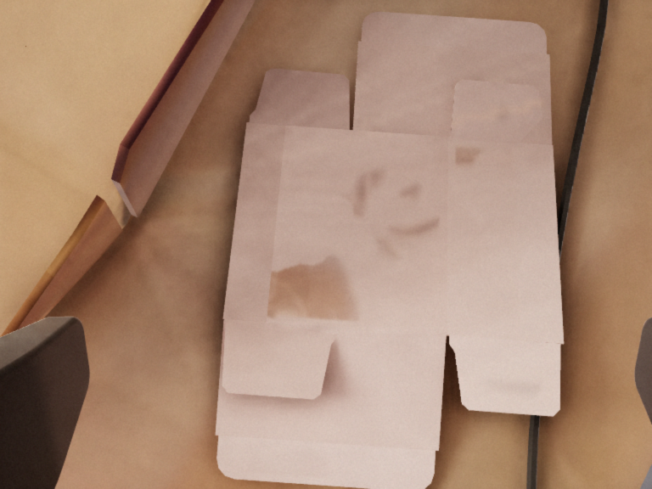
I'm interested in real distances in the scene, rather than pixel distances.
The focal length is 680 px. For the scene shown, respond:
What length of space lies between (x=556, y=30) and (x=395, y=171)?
0.10 metres

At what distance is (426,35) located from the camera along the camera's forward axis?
11.50 inches

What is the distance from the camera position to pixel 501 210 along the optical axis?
26.8 cm

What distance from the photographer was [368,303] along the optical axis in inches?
9.97

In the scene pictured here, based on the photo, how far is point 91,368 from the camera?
258mm

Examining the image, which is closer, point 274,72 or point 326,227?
point 326,227

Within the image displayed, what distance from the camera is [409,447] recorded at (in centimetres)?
24.9

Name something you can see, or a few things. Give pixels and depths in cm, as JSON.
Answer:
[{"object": "black cable", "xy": [564, 217], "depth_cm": 27.0}, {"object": "flattened small box", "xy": [355, 243], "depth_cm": 26.1}]

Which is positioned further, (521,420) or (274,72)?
(274,72)

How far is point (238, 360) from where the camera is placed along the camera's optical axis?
24.5cm

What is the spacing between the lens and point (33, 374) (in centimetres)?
7.7

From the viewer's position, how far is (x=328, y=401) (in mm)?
249

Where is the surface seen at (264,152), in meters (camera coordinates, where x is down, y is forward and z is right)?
(-0.037, 0.273, -0.025)

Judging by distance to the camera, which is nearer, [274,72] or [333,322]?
[333,322]

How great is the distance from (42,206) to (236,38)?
0.11 m

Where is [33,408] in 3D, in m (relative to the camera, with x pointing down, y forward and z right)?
(0.018, 0.077, -0.033)

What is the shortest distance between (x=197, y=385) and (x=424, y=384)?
8.4cm

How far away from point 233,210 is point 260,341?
0.06 meters
